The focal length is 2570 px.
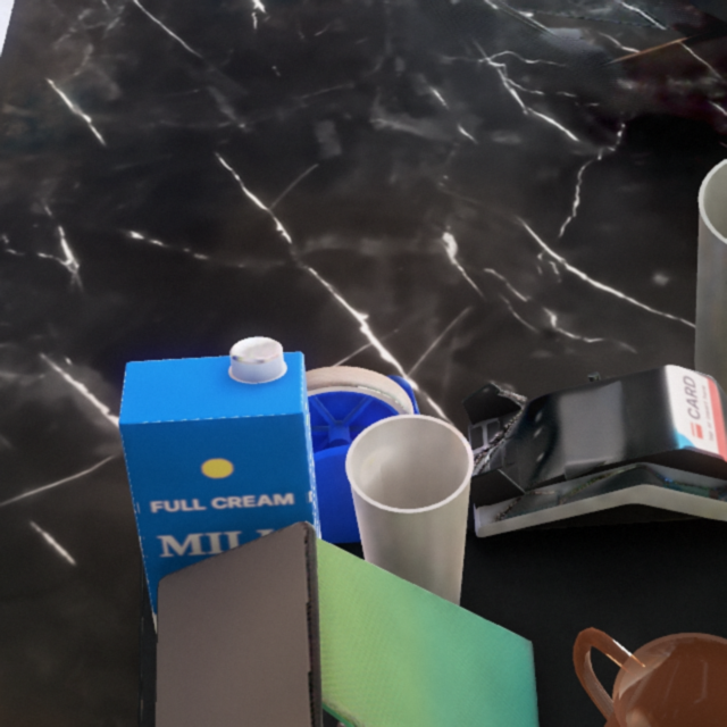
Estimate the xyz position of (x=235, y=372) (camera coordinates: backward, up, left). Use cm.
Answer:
(-131.2, -0.4, 6.5)

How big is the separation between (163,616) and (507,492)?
22.7 centimetres

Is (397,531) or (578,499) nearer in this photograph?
(397,531)

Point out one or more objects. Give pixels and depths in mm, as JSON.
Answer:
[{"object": "cup", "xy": [392, 484], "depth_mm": 1409}]

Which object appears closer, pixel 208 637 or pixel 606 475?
pixel 208 637

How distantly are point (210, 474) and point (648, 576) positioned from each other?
288mm

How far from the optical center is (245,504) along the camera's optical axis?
1.331 meters

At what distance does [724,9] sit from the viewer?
1.400m

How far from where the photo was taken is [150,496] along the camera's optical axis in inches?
52.08

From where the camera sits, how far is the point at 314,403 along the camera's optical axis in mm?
1441

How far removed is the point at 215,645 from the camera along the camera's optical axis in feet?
4.238

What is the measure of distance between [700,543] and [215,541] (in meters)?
0.297

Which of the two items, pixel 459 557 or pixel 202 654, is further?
pixel 459 557

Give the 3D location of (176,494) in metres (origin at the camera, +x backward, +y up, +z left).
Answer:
(-1.322, -0.067, 0.096)

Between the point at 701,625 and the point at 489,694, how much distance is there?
0.155 meters

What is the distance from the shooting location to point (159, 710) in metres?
1.297

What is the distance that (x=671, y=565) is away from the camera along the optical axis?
1464 millimetres

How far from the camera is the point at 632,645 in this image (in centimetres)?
142.8
